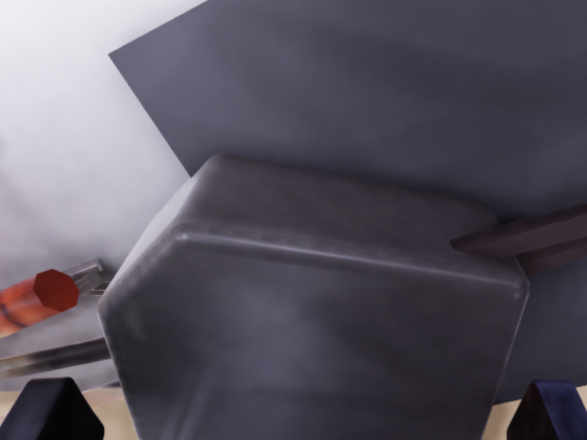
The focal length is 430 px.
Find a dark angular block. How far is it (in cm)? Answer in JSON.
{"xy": [300, 294], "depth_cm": 6.8}
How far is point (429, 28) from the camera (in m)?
0.068
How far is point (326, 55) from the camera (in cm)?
7.1
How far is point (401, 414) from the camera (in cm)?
8.7
